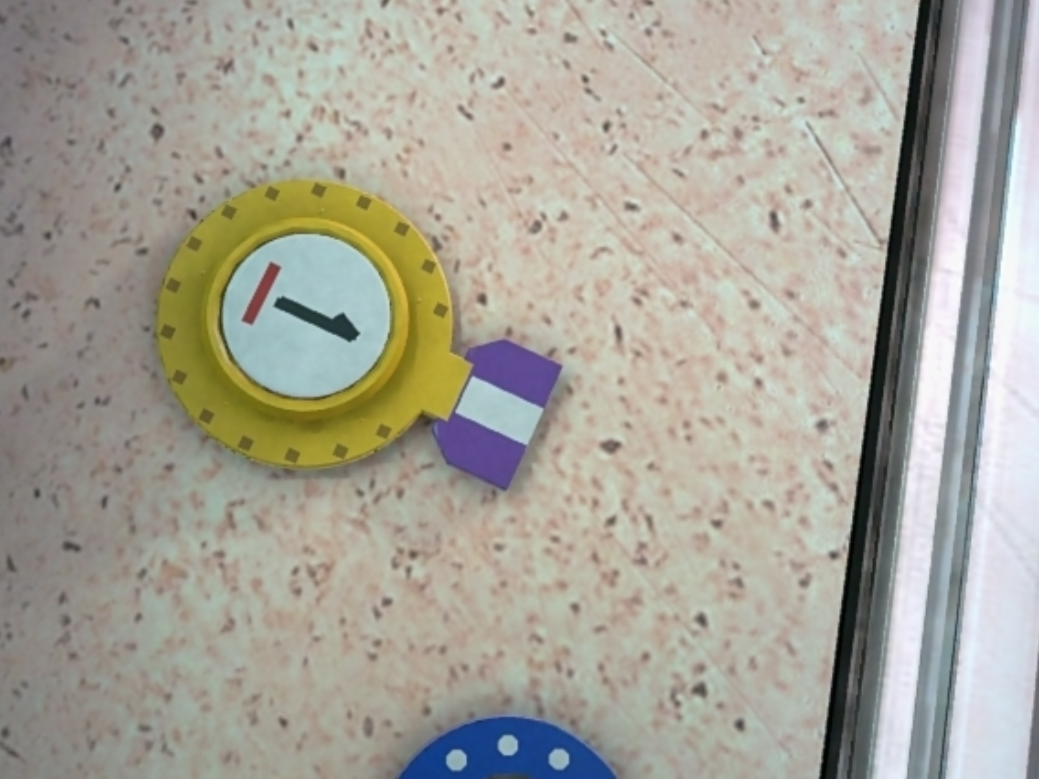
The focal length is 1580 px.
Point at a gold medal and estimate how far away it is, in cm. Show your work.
Position in the image: (465, 403)
Edge pixels: (170, 264), (534, 427)
Span in pixels = √((534 − 170)² + (427 − 264)²) = 399 px
Actual span ≈ 9.8 cm
Distance = focal length × actual span ÷ span in pixels = 1580 × 9.8 ÷ 399 = 38.8 cm
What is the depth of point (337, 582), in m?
0.38
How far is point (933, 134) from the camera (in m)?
0.43
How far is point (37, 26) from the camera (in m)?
0.40
